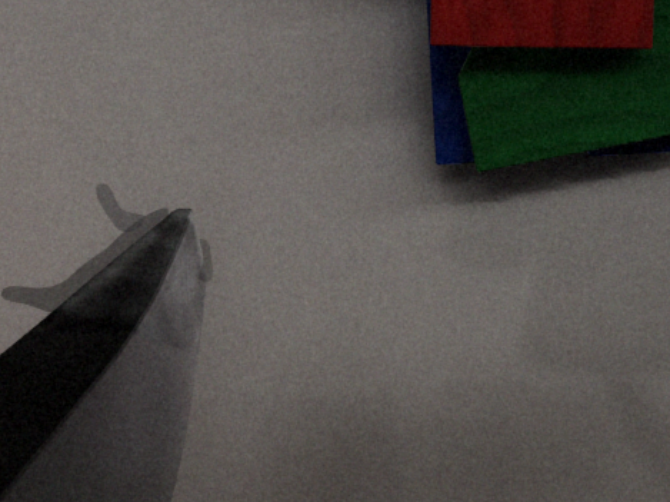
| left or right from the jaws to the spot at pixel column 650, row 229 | right |
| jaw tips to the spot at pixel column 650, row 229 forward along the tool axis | 4 cm |
